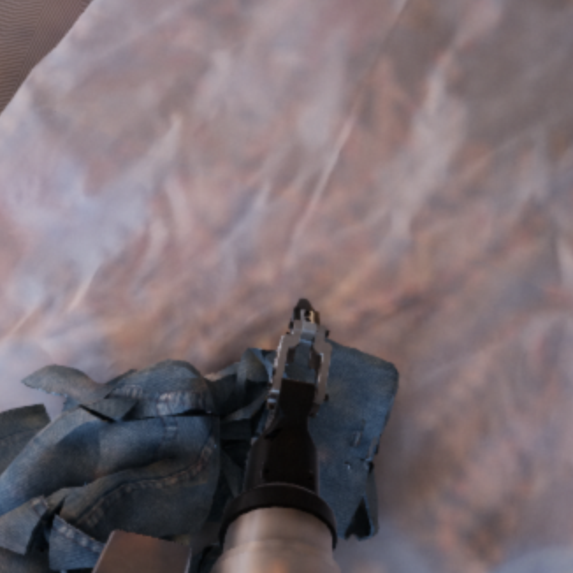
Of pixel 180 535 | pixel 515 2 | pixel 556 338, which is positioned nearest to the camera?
pixel 180 535

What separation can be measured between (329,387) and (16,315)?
1.253ft

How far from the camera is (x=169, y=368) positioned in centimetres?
39.9

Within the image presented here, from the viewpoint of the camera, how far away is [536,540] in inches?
16.83

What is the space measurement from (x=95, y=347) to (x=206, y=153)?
27.2 centimetres

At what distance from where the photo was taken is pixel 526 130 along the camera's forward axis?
0.65 meters

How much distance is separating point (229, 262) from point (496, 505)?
37.6cm

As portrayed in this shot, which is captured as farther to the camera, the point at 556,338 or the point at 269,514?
the point at 556,338

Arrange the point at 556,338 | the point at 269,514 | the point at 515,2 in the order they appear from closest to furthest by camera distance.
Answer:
1. the point at 269,514
2. the point at 556,338
3. the point at 515,2

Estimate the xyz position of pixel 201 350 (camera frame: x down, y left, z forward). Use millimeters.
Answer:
(70, 89, 521)

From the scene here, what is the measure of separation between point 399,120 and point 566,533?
0.52 m

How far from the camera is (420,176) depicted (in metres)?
0.61

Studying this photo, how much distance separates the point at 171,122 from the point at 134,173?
0.314 feet

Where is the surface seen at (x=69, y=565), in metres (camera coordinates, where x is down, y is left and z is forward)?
(0.192, 0.148, 0.334)

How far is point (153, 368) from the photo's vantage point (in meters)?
0.40

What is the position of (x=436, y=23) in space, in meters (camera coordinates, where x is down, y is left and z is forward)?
(-0.385, -0.224, 0.740)

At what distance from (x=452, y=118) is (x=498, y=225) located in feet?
0.55

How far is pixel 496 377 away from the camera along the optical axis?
51.1cm

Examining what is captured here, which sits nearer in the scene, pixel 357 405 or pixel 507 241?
pixel 357 405

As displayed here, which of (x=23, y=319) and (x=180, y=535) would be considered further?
(x=23, y=319)

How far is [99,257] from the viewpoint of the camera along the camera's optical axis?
1.927ft

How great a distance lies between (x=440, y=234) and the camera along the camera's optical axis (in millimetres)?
573

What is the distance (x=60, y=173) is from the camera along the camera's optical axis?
633 millimetres
